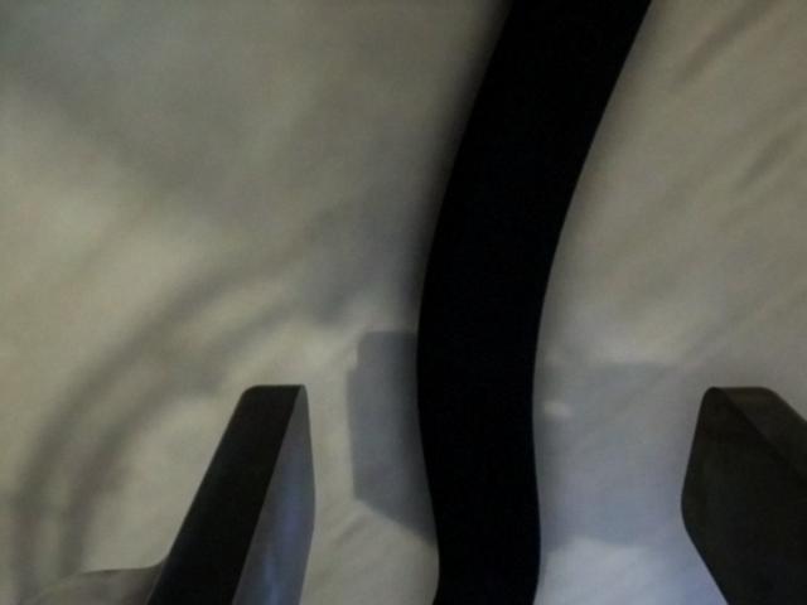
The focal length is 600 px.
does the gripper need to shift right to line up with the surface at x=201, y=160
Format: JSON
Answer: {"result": false}
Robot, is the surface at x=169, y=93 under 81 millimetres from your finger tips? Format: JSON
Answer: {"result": true}
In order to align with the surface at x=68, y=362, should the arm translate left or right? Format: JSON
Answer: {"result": "left"}
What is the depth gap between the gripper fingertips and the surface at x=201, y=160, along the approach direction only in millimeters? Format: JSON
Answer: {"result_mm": 19}
